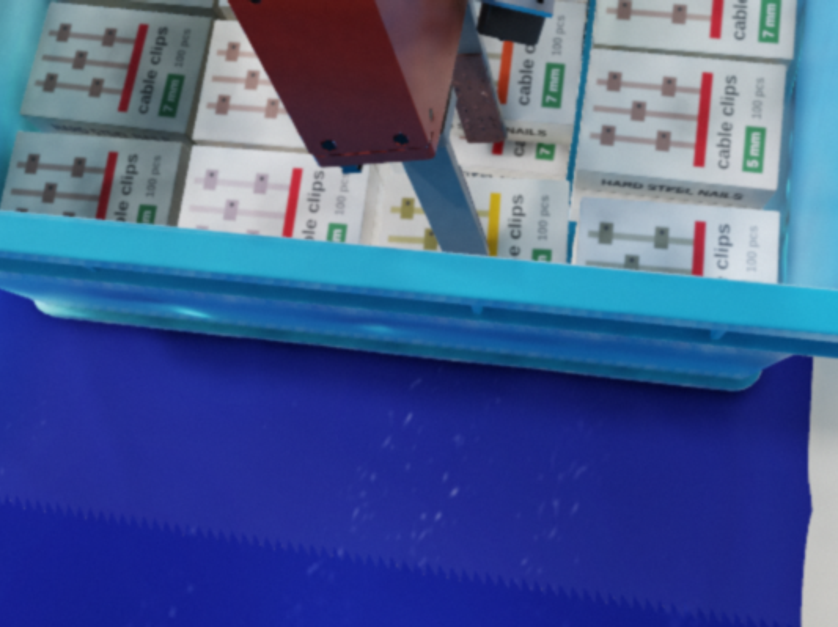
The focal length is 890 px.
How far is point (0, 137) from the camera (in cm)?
46.0
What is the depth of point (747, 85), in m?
0.430
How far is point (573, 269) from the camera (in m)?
0.266
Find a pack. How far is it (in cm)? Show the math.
Position in the image: (736, 118)
Endpoints: (582, 119), (781, 137)
Size in the image = sqrt((781 - 582)^2 + (137 - 119)^2) = 200 px
Real size ≈ 9.4 cm
Distance = focal length * real size / size in the image = 890 * 9.4 / 200 = 41.8 cm
